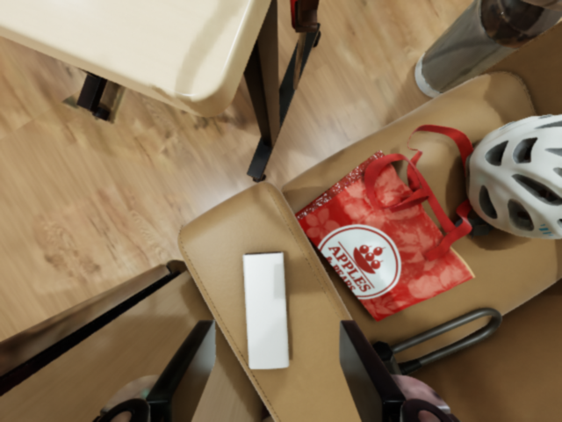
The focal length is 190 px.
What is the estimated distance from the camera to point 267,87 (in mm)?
389

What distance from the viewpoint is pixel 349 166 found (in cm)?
40.2

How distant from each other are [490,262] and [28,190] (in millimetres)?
1655

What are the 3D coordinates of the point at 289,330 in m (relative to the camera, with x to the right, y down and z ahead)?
(0.007, 0.099, 0.157)

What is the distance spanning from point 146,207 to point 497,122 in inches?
45.48

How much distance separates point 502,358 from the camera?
37.5 centimetres

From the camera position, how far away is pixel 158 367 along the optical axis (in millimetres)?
521

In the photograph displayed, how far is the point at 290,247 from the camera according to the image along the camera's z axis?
0.157 m

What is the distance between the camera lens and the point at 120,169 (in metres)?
0.840

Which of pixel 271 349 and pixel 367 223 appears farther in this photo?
pixel 367 223

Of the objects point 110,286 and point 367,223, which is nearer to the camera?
point 367,223

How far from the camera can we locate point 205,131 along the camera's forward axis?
83.3 centimetres

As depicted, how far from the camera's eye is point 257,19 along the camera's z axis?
123 mm

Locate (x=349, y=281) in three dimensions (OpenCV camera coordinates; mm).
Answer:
(139, 144, 383)

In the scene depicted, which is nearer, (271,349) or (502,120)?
(271,349)

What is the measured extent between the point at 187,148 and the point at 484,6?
3.572ft

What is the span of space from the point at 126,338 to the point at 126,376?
8.3 centimetres

